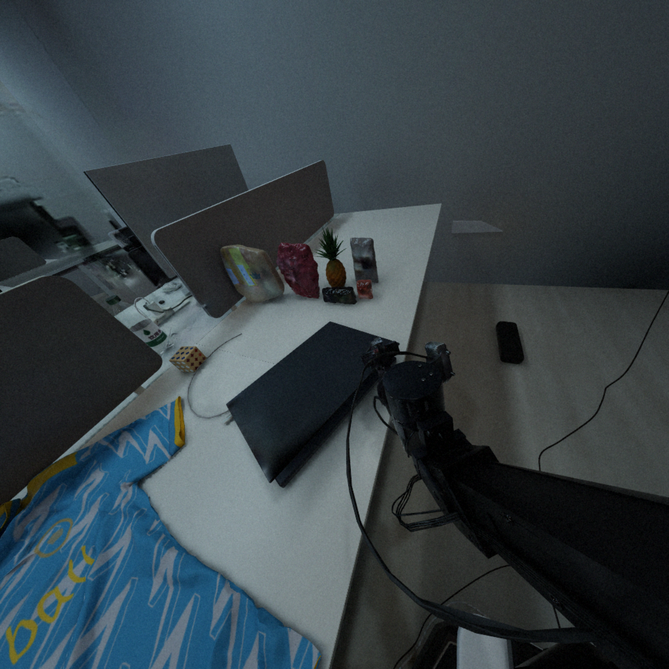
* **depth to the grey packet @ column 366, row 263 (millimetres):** 748
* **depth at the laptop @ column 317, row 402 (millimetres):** 416
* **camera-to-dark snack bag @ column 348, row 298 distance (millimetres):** 716
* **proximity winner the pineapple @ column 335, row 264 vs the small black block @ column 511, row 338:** pineapple
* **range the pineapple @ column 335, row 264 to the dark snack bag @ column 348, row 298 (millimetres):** 132
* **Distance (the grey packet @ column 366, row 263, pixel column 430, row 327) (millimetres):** 1076
